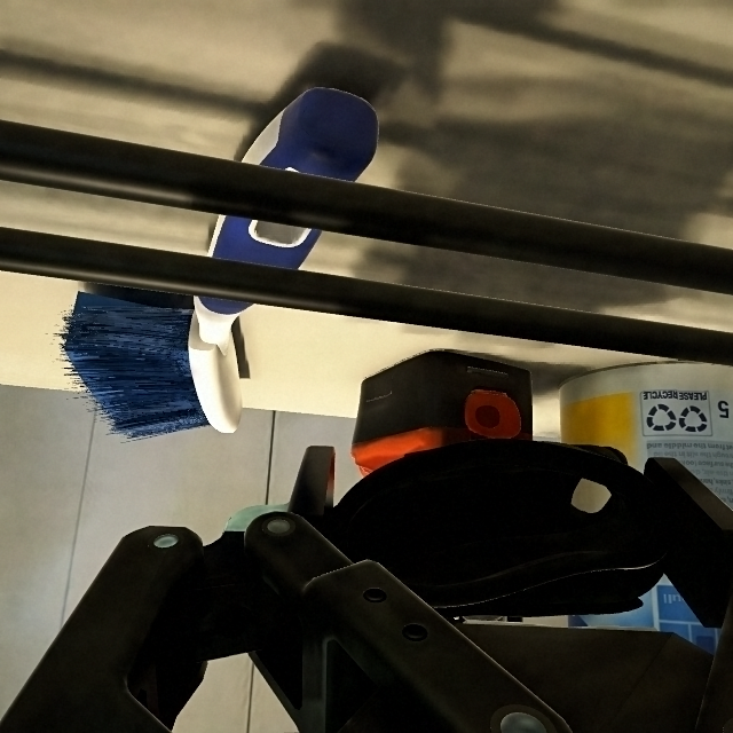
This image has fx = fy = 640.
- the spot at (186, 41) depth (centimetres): 13.6
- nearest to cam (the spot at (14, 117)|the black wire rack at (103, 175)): black wire rack at (103, 175)
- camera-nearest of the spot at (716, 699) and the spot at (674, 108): spot at (716, 699)
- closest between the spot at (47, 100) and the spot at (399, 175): spot at (47, 100)
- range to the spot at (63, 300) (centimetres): 29.2
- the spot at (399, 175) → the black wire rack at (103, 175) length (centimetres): 9.6
